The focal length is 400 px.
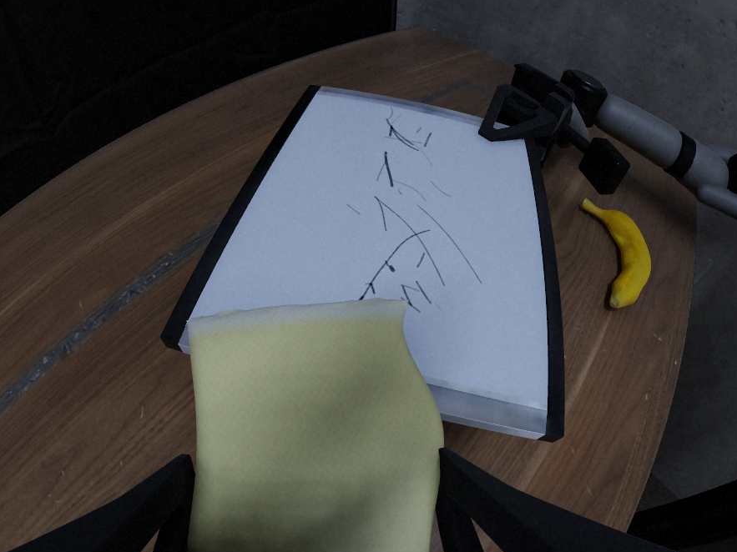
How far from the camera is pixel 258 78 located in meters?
0.60

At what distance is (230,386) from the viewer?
10.8cm

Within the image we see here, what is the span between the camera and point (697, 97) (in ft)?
1.88

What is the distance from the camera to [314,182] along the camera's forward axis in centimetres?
26.5

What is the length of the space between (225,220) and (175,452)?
0.547 feet

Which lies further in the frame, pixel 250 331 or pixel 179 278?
pixel 179 278

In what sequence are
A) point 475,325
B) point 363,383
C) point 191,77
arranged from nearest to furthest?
point 363,383 < point 475,325 < point 191,77

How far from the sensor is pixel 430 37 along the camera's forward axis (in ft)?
2.75

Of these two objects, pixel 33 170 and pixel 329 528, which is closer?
pixel 329 528

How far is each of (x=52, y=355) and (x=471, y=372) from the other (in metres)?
0.34

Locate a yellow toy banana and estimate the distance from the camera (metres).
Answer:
[622, 223], 0.438 metres

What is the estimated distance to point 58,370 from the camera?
26.3 cm

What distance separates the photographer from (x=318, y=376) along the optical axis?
0.11 m

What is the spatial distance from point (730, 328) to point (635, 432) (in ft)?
2.62

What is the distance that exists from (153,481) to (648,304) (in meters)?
0.50

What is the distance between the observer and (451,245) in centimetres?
24.4

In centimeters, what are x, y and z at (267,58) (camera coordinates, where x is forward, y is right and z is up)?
(63.7, -16.6, 39.2)

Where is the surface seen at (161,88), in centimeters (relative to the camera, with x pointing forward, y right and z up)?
(49.9, -29.2, 28.6)
